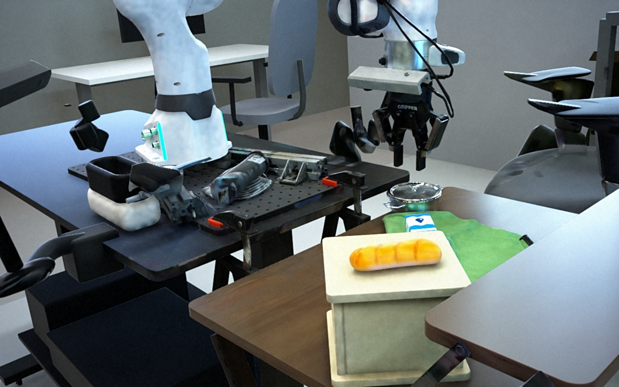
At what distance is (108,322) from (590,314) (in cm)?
143.7

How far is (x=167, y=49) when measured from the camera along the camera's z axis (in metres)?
1.180

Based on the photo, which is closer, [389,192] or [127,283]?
[389,192]

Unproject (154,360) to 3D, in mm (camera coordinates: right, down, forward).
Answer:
(-375, 406, 1515)

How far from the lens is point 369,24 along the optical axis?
1006 millimetres

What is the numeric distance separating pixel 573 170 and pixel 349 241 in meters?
1.312

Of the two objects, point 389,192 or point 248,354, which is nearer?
point 389,192

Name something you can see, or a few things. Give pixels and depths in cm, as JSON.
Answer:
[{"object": "dark grey cylinder", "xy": [230, 184], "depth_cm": 111.5}, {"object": "bread loaf", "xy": [376, 259], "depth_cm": 66.2}]

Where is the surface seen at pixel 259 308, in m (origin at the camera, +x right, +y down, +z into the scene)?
(-0.067, 0.154, 0.833)

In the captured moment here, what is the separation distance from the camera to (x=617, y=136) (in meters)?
1.434

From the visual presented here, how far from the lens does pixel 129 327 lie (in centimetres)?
167.3

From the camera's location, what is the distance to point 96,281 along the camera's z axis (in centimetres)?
181.2

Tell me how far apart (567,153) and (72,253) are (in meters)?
1.574

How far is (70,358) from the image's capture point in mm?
1549

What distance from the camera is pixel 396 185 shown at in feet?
3.848

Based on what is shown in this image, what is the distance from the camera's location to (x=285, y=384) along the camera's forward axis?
4.122 feet

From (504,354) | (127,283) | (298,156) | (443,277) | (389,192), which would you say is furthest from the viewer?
(127,283)

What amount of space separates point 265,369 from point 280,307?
1.523 ft
